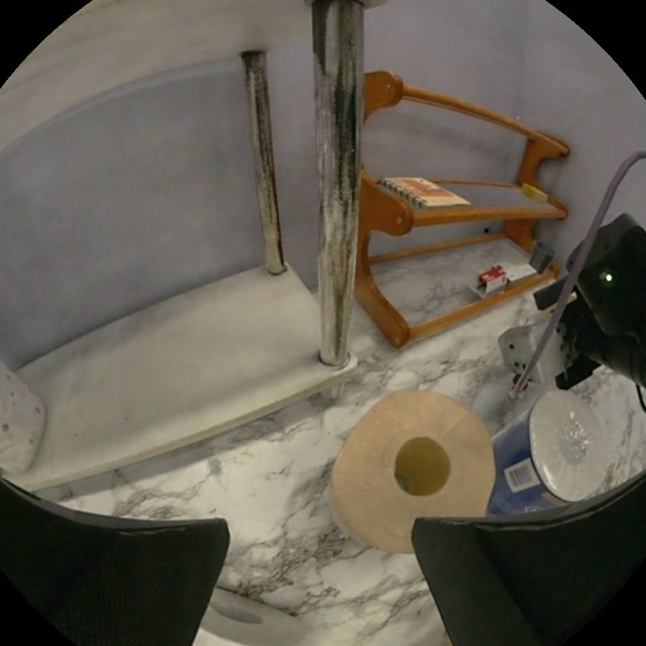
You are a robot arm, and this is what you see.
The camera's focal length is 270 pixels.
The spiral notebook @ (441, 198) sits 29.5 centimetres from the camera.
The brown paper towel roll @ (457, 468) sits 14.6 centimetres from the camera.
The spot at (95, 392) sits 22.2 centimetres from the camera.
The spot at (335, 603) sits 15.0 centimetres from the camera.
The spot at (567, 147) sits 32.0 centimetres from the camera.
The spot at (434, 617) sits 12.9 centimetres from the camera.
